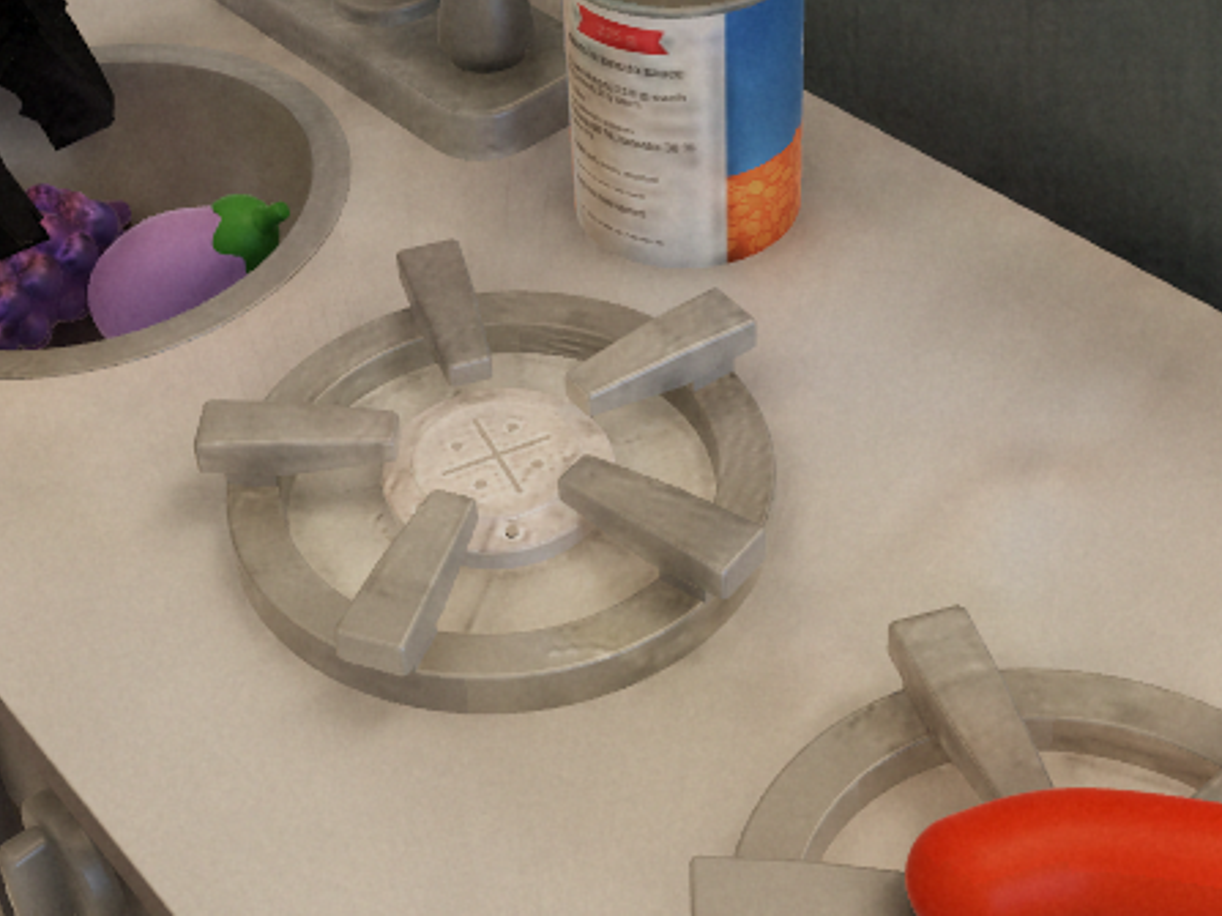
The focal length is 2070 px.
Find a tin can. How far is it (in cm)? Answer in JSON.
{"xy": [679, 124], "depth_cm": 52.8}
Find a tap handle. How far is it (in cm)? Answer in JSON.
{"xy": [496, 15], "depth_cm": 60.1}
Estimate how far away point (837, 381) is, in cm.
51.6
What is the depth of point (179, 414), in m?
0.53
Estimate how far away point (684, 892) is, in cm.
40.6
